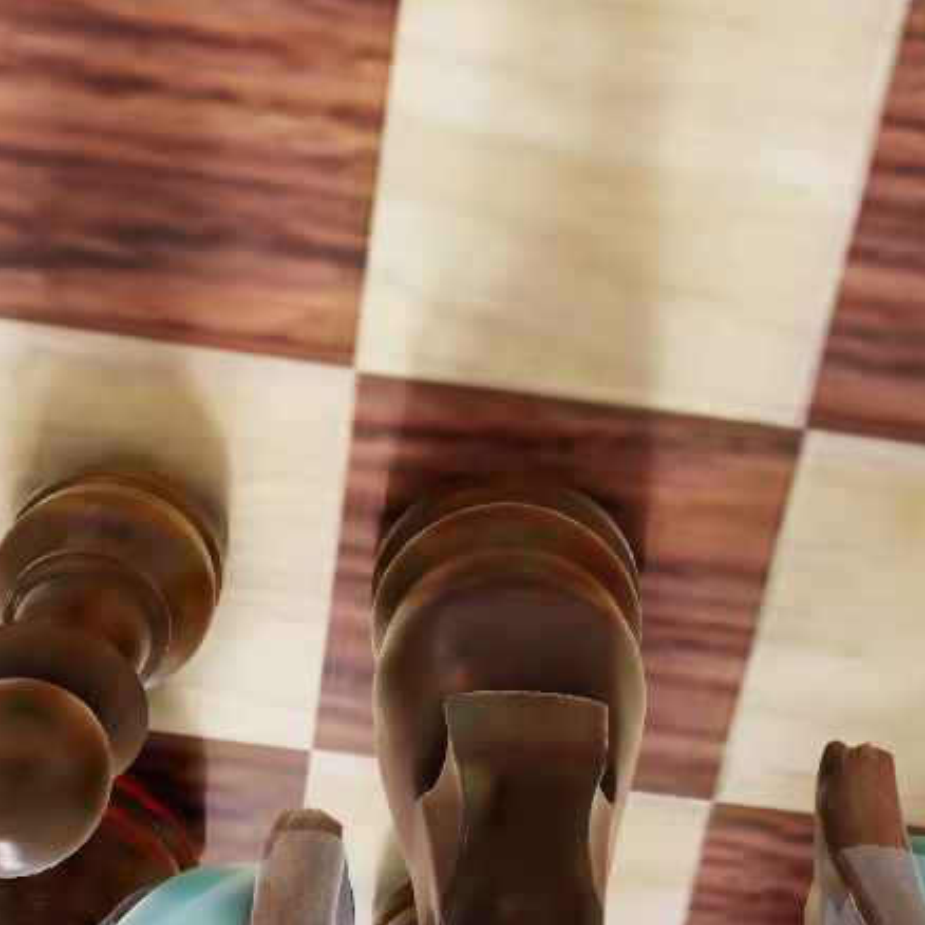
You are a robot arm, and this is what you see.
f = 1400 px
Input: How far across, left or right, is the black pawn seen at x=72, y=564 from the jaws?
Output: left by 34 mm
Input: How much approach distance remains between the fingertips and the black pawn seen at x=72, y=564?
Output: around 22 mm
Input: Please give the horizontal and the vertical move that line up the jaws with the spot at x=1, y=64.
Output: left by 38 mm and up by 29 mm
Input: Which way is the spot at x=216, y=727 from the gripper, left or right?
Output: left
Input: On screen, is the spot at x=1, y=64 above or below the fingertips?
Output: above
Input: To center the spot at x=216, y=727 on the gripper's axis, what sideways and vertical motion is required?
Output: left by 28 mm and down by 18 mm
